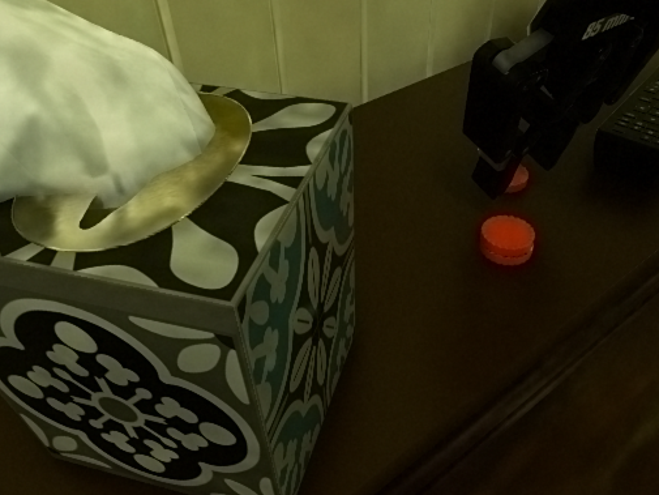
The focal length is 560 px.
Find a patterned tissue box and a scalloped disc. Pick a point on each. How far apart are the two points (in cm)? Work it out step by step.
Patterned tissue box: pixel (171, 340), depth: about 15.4 cm
Scalloped disc: pixel (496, 238), depth: about 33.7 cm
Offset across the image: about 14.1 cm
Depth offset = 33.7 - 15.4 = 18.3 cm
Straight-line distance = sqrt(offset across the image^2 + depth offset^2) = sqrt(14.1^2 + 18.3^2) = 23.1 cm
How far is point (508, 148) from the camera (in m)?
0.28
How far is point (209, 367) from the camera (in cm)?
16.0
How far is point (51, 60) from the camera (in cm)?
16.3
